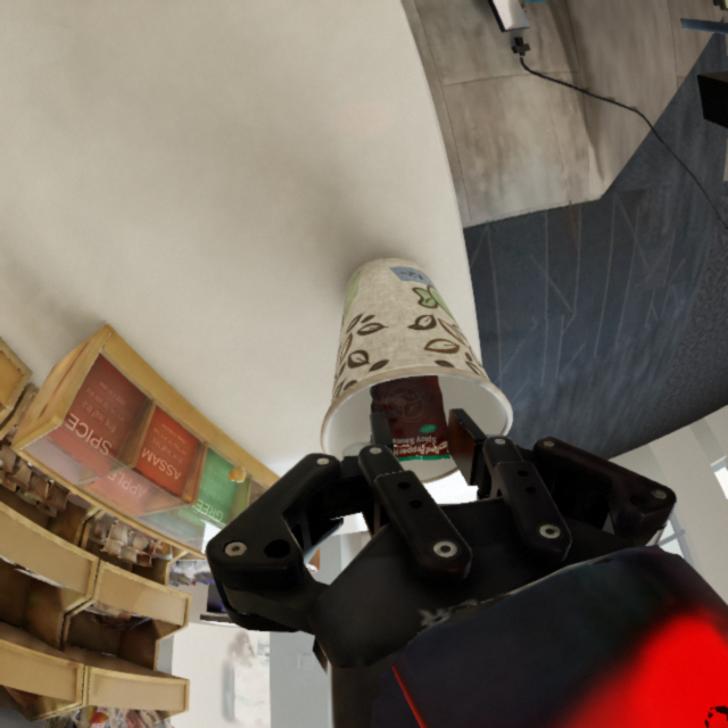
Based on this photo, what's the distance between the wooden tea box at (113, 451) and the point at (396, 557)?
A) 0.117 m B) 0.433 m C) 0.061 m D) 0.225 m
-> D
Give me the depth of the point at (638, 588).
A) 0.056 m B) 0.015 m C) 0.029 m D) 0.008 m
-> C
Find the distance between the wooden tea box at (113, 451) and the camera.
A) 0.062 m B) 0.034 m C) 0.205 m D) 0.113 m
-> C
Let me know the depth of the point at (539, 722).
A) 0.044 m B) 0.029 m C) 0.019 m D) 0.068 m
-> C
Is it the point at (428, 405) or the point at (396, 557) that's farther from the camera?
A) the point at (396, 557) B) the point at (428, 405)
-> B
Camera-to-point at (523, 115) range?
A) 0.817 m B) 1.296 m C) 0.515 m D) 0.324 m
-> A
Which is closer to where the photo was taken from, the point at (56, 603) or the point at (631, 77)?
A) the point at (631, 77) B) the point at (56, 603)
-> B
